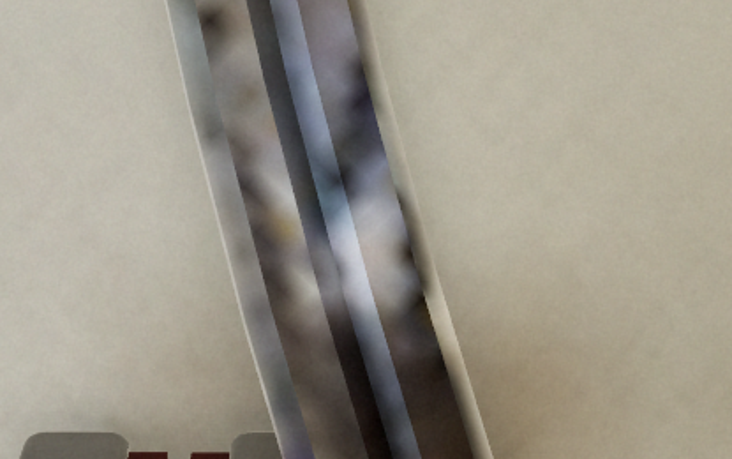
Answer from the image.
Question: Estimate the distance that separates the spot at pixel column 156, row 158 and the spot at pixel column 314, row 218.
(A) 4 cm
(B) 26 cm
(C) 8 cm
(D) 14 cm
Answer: A

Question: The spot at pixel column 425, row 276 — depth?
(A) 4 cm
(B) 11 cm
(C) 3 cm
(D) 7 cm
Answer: D

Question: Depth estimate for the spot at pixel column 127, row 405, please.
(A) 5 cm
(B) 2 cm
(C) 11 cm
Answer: C

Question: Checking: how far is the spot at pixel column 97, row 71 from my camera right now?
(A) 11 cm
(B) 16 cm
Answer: A

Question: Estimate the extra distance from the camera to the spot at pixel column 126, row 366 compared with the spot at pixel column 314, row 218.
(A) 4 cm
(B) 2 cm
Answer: A

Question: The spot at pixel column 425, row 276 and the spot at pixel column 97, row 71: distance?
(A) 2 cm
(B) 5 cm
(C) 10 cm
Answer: B

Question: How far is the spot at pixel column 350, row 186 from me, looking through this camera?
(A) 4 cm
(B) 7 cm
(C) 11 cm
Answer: B

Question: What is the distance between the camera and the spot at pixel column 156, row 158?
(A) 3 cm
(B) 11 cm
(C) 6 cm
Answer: B

